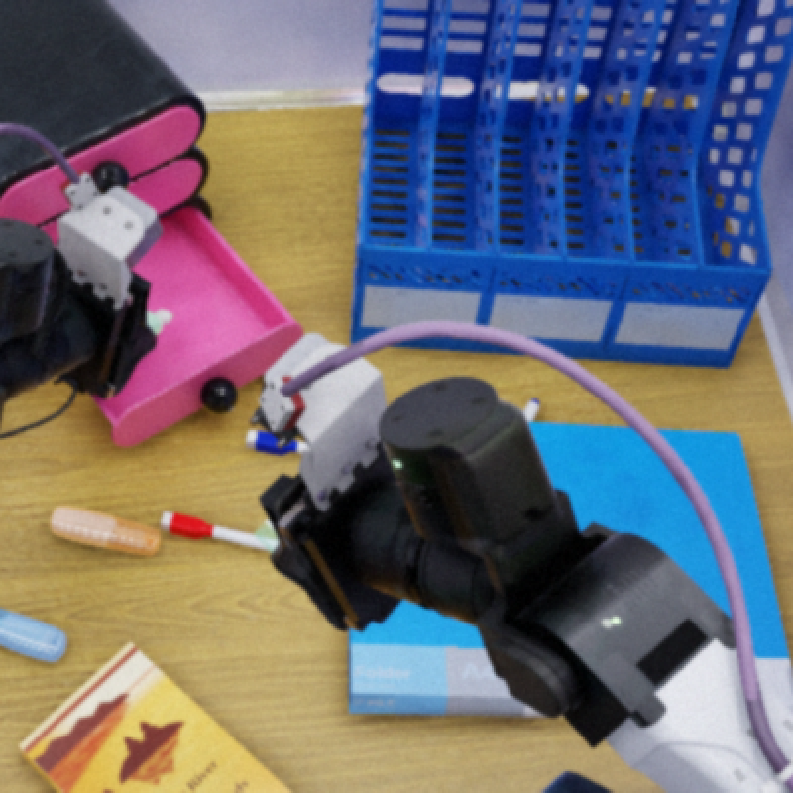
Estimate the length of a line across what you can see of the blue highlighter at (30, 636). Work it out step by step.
Real span ≈ 5.1 cm
Endpoints: (0, 627), (65, 648)
Apparent span = √((65 - 0)² + (648 - 627)²) = 68 px
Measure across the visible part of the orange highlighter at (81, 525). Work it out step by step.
Real span ≈ 4.7 cm
Endpoints: (50, 517), (108, 532)
Apparent span = √((108 - 50)² + (532 - 517)²) = 60 px
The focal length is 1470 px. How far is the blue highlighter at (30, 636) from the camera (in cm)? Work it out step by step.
Distance = focal length × real span / apparent span = 1470 × 5.1 / 68 = 110.2 cm
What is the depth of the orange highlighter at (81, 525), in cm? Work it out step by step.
Distance = focal length × real span / apparent span = 1470 × 4.7 / 60 = 115.2 cm
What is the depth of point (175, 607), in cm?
108.8
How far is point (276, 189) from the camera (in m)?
1.321
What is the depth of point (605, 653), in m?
0.625
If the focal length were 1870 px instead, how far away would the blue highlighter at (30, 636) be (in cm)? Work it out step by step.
Distance = focal length × real span / apparent span = 1870 × 5.1 / 68 = 140.2 cm
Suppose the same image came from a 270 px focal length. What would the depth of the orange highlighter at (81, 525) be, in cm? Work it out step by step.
Distance = focal length × real span / apparent span = 270 × 4.7 / 60 = 21.1 cm
